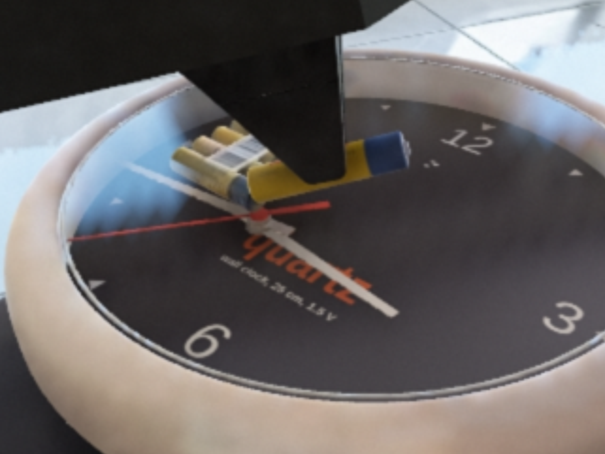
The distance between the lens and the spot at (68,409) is 19.1cm.
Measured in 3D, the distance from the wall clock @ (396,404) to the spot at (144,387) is 6.2cm.
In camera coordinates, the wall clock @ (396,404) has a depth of 16.8cm.
